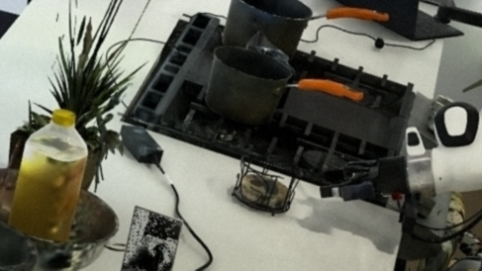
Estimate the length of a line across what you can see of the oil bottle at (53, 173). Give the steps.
True span ≈ 10.8 cm
Edge pixels: (20, 166), (82, 180)
Span in the image = sqrt((82 - 20)^2 + (180 - 166)^2) = 64 px
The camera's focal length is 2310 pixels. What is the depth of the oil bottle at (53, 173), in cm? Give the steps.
Distance from the camera = focal length * true span / span in the image = 2310 * 10.8 / 64 = 389.8 cm
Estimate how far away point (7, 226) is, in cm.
379.8
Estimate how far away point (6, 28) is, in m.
5.814
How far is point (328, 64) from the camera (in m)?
5.395
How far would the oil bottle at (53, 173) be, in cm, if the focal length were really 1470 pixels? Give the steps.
Distance from the camera = focal length * true span / span in the image = 1470 * 10.8 / 64 = 248.1 cm
